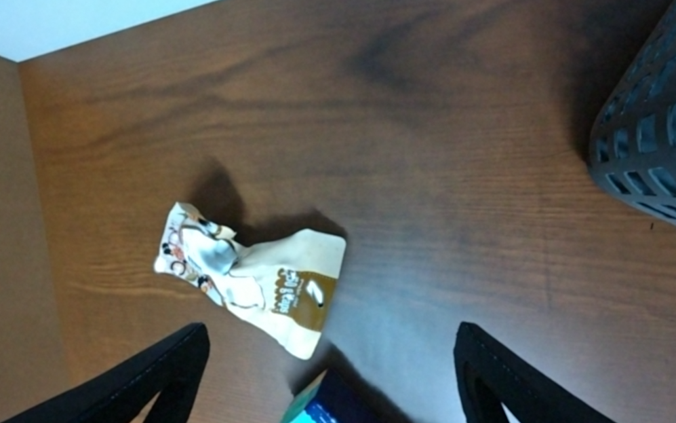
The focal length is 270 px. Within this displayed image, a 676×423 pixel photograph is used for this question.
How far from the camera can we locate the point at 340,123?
0.969 feet

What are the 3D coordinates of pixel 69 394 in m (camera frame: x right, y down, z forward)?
(-0.051, 0.035, 0.048)

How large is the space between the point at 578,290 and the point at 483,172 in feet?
0.445

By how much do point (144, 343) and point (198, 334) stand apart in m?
0.418

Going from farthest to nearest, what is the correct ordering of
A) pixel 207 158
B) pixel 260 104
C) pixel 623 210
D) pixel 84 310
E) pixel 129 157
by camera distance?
pixel 84 310 → pixel 129 157 → pixel 207 158 → pixel 260 104 → pixel 623 210

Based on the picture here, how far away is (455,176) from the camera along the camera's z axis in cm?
26.6

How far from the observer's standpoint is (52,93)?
0.409 meters

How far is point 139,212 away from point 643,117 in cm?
49.8

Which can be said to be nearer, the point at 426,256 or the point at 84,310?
the point at 426,256

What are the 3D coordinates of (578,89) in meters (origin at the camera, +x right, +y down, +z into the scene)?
(0.205, -0.102, 0.241)

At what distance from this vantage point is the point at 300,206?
309 mm

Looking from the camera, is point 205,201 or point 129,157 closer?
point 205,201

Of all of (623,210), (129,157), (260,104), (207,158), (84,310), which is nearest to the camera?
(623,210)

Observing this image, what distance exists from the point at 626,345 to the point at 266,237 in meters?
0.364

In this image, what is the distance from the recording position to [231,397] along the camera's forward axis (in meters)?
0.341

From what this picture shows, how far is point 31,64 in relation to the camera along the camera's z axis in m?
0.418

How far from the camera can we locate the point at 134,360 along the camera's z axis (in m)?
0.060

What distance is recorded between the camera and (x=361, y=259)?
11.50 inches

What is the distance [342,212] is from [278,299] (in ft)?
0.393

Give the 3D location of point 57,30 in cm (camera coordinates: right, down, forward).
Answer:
(-36.7, -23.2, 36.5)

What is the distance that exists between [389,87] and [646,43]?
0.181 m

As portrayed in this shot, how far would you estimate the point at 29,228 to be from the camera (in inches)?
16.08

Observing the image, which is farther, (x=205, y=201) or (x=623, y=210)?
(x=205, y=201)
